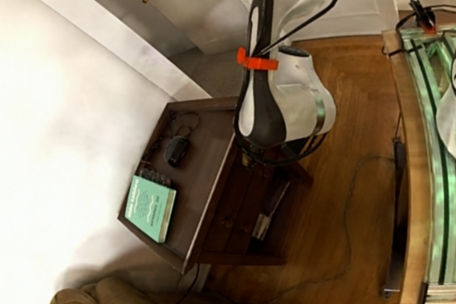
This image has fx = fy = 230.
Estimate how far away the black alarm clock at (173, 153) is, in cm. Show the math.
True size ≈ 9.3 cm
Edge pixels: (168, 163), (182, 137)
Size in pixels = √((182 − 168)² + (163 − 137)²) = 30 px
Depth = focal length × true size / size in pixels = 230 × 9.3 / 30 = 71.3 cm
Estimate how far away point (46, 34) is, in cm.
52.1
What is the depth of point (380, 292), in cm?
69.5
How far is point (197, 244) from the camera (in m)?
0.528
